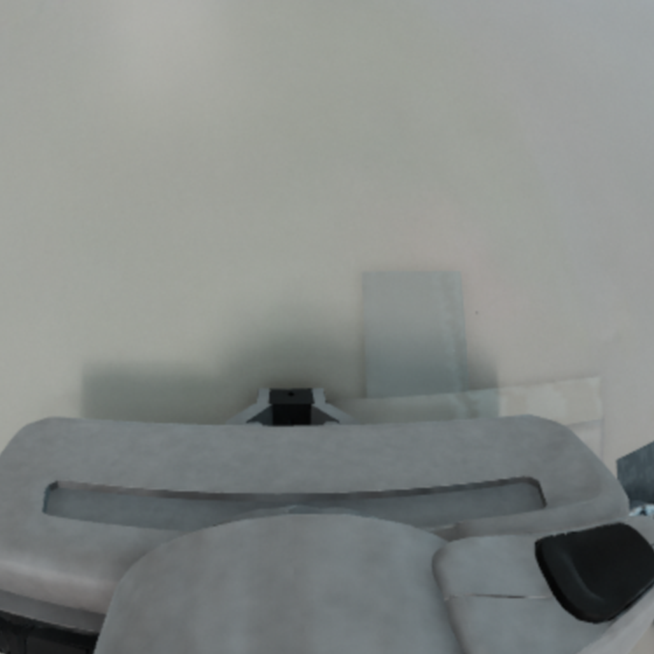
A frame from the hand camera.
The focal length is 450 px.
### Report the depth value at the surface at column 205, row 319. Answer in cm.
20.6 cm

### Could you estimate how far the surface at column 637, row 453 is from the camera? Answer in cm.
22.2 cm

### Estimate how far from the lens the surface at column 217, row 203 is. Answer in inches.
8.4 in

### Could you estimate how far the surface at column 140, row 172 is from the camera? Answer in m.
0.210 m

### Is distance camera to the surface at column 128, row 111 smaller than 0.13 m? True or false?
False

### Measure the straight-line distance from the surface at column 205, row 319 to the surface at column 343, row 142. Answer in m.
0.116 m

